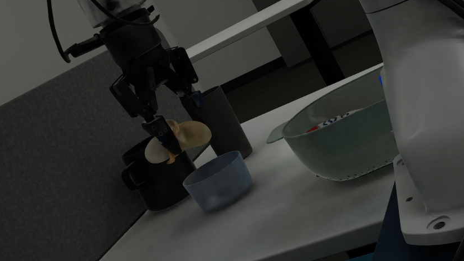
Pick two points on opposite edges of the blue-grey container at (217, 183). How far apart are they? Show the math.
True size ≈ 10.5 cm
Endpoints: (192, 198), (246, 166)
Size in pixels = √((246 − 192)² + (198 − 166)²) = 63 px
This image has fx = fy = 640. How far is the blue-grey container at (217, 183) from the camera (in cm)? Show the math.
Depth = focal length × true size ÷ size in pixels = 640 × 10.5 ÷ 63 = 106.7 cm
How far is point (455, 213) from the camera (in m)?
0.419
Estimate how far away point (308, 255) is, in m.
0.766
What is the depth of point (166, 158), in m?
0.975
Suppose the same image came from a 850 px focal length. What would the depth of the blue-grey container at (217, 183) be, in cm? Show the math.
Depth = focal length × true size ÷ size in pixels = 850 × 10.5 ÷ 63 = 141.7 cm
